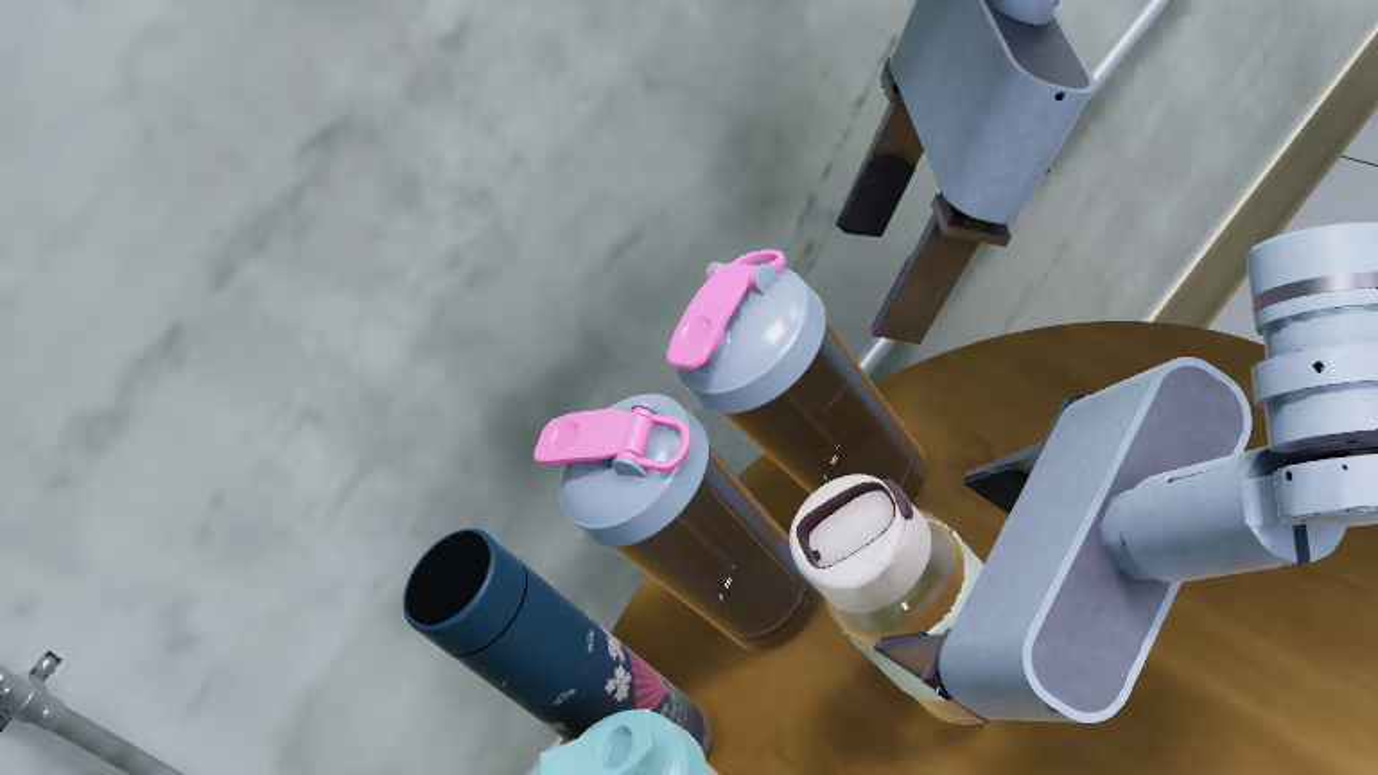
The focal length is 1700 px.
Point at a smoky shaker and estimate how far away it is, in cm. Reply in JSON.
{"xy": [831, 420], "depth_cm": 100.4}
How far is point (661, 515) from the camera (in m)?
0.956
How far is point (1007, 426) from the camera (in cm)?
106.8
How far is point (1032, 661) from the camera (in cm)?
65.3
